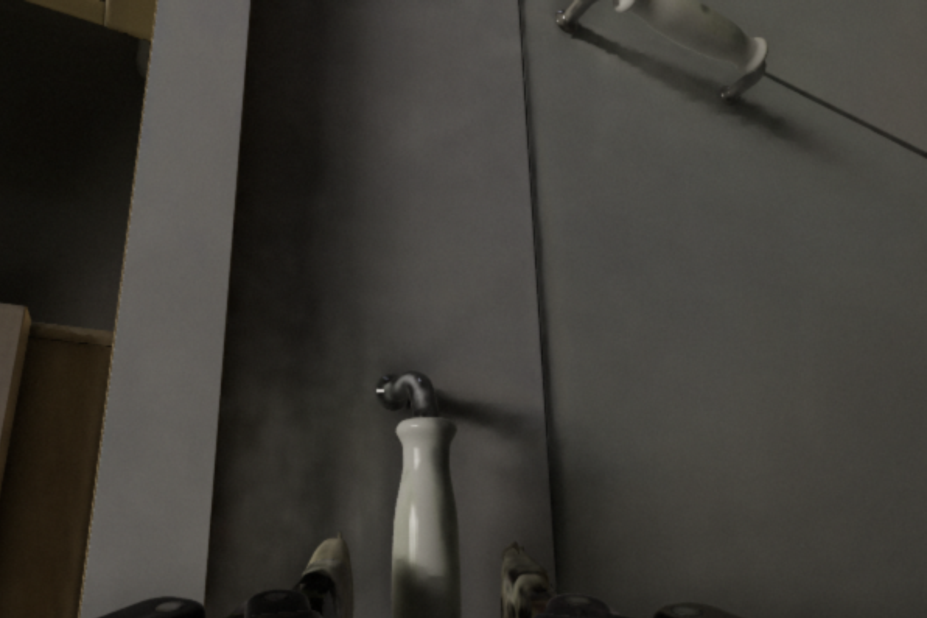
Vertical fingertip aim correction toward pixel (703, 360) (wrist cam): Up
pixel (470, 238) alignment move from the gripper's centerline: 17 millimeters right, 114 millimeters up
end effector lateral offset to pixel (856, 505): 235 millimeters right
L/R offset from the jaws to pixel (703, 360): 137 millimeters right
forward TCP travel left to pixel (856, 505): 158 millimeters
pixel (470, 238) forward offset from fingertips along the tool axis: 66 millimeters
